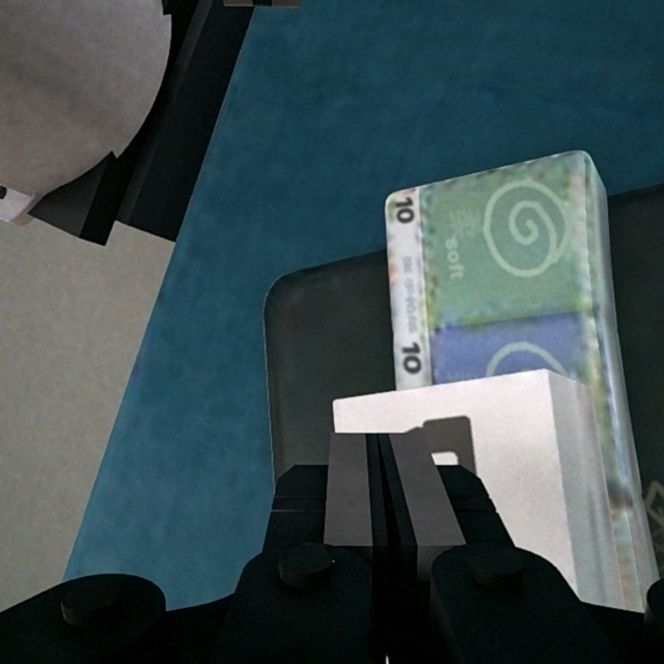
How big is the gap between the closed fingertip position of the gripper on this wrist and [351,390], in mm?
212

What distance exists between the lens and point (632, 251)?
27.4 cm

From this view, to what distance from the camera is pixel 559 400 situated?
0.628ft

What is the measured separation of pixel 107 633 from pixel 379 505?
0.114 ft

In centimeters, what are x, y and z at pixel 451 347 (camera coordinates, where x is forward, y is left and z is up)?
(25.6, -4.0, -0.5)

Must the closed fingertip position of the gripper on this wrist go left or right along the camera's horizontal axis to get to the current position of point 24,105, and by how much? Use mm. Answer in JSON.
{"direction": "left", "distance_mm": 150}

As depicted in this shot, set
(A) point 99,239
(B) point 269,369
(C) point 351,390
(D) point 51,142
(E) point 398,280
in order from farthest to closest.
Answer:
(A) point 99,239 → (D) point 51,142 → (B) point 269,369 → (C) point 351,390 → (E) point 398,280

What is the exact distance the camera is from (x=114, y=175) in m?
0.40

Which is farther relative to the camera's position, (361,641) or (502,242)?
(502,242)

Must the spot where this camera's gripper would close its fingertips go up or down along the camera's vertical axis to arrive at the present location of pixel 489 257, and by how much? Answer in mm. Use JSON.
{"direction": "up", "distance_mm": 50}

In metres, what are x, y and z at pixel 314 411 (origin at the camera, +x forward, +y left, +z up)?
(0.329, 0.007, -0.034)

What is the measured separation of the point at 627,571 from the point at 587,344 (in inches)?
2.62

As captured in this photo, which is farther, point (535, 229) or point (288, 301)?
point (288, 301)

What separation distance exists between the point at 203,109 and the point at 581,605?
397mm

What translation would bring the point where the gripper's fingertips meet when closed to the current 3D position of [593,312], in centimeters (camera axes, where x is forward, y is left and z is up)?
(12.7, -7.4, 3.2)

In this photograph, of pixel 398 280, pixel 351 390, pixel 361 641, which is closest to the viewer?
pixel 361 641

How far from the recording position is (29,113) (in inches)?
14.38

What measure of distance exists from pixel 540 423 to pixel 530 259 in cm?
7.9

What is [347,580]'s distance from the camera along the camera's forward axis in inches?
2.75

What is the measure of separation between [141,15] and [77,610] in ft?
1.23

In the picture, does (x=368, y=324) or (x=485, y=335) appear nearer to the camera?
(x=485, y=335)

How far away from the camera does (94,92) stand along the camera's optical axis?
0.37 meters

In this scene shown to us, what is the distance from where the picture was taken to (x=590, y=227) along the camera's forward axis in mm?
243

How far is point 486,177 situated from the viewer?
0.850 feet

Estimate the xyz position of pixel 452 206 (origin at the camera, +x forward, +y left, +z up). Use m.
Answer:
(0.263, -0.041, 0.043)

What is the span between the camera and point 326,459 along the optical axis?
0.32 meters

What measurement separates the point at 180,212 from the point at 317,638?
1.298 feet
